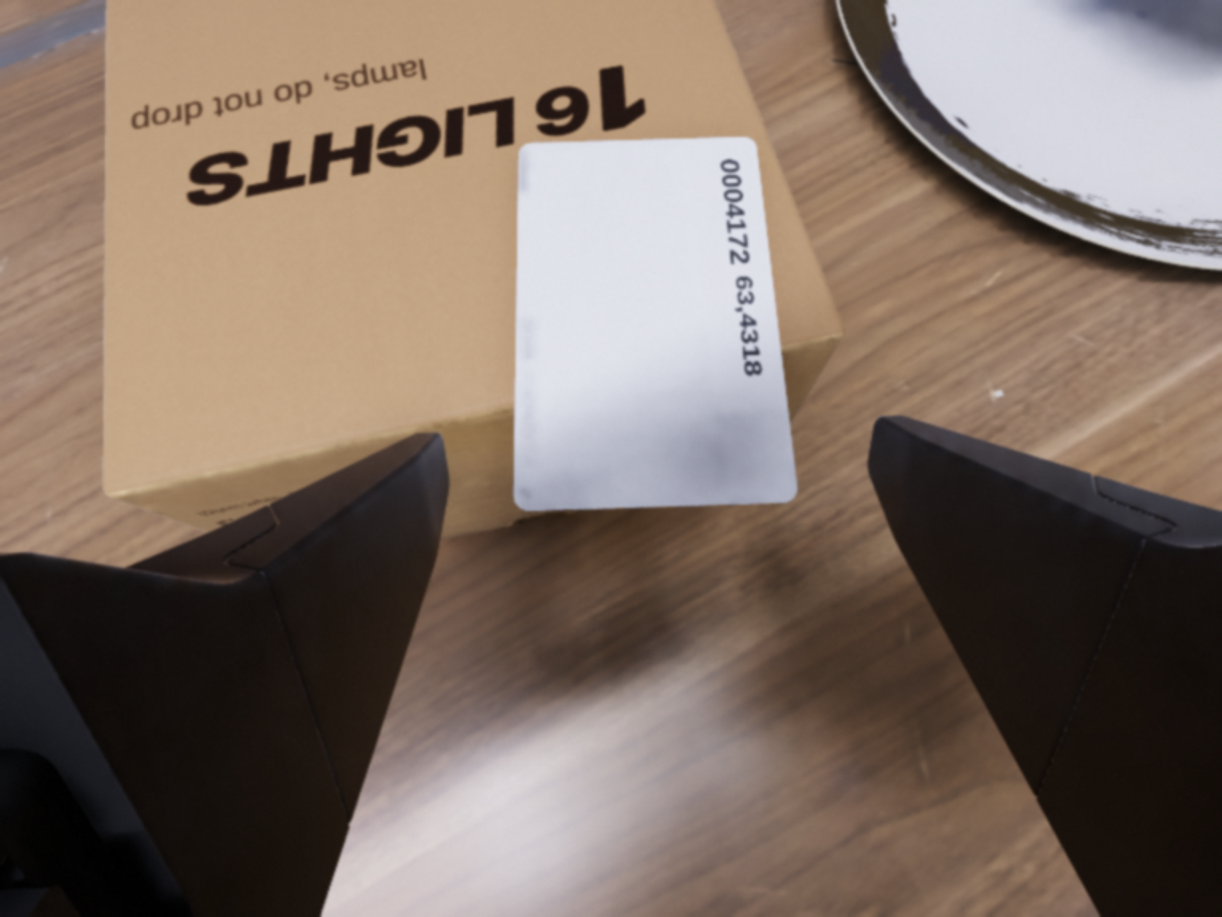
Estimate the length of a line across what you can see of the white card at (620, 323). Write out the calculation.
True size: about 5.4 cm
Endpoints: (515, 327), (778, 319)
Apparent size = sqrt((778 - 515)^2 + (327 - 319)^2) = 263 px
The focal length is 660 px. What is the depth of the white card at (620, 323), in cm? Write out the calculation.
Distance from the camera = focal length * true size / apparent size = 660 * 5.4 / 263 = 13.6 cm
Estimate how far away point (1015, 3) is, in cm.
27.6
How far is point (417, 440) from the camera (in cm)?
10.3
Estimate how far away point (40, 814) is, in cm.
4.4
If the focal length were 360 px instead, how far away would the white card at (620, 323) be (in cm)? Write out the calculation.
Distance from the camera = focal length * true size / apparent size = 360 * 5.4 / 263 = 7.4 cm
